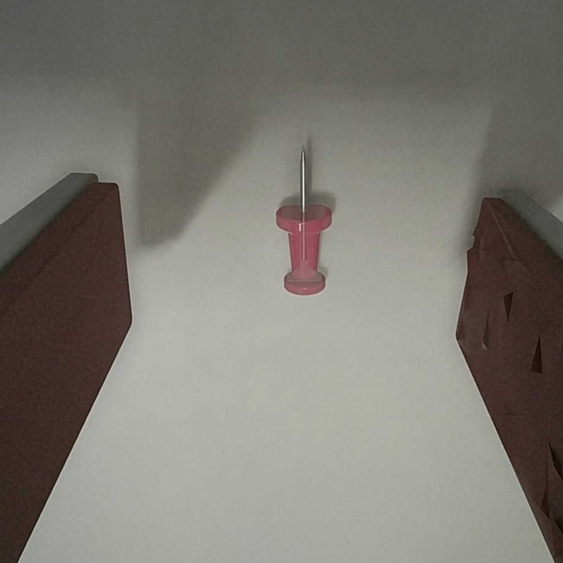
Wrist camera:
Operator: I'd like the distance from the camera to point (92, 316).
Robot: Around 65 mm.
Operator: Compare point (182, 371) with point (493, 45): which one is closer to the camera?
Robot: Point (493, 45).
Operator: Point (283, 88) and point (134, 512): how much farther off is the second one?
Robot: Around 30 mm.
